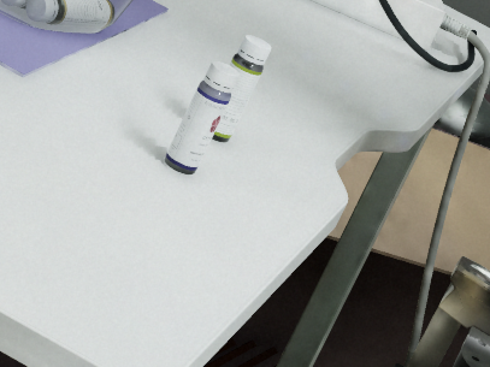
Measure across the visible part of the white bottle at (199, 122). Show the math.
Physical size ≈ 6.4 cm
Endpoints: (176, 170), (216, 89)
Size in pixels = sqrt((216 - 176)^2 + (170 - 89)^2) = 90 px
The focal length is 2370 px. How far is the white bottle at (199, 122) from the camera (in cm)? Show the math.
Depth = focal length * physical size / size in pixels = 2370 * 6.4 / 90 = 168.5 cm
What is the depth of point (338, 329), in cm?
296.9
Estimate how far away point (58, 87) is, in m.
1.67
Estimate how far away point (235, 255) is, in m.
1.51
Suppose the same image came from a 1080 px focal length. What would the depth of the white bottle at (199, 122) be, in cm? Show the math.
Depth = focal length * physical size / size in pixels = 1080 * 6.4 / 90 = 76.8 cm
